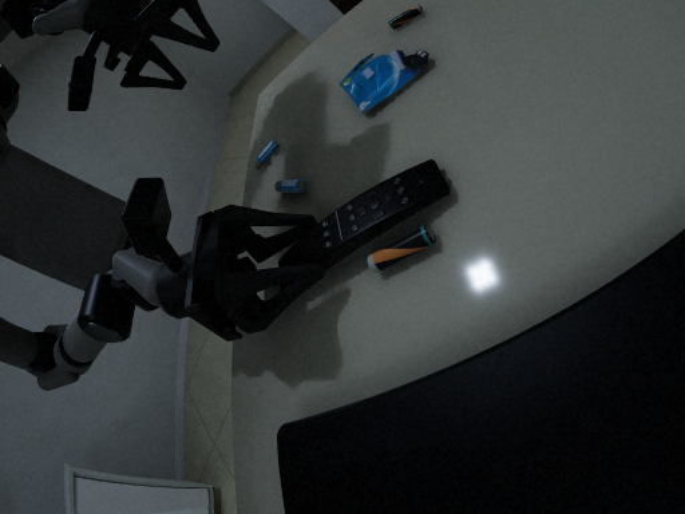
The blue battery at (280, 188) is how far from the camera? A rough figure will do.
37 cm.
farther from camera: the surface at (660, 451) than the surface at (451, 0)?
No.
what is distance of the surface at (293, 317) to the camera
A rough figure will do.
29 cm.
As seen in the photo, which lies farther from the camera: the black remote control at (372, 204) or the blue packet at (380, 75)?
The blue packet.
How far from the black remote control at (372, 204) is the blue packet at (380, 75)? A rough figure will do.
18 cm.
Need the closer of the surface at (365, 309) and the surface at (84, 263) to the camera.
The surface at (365, 309).
depth check: the surface at (514, 291) vs the surface at (418, 344), which is farther
The surface at (418, 344).
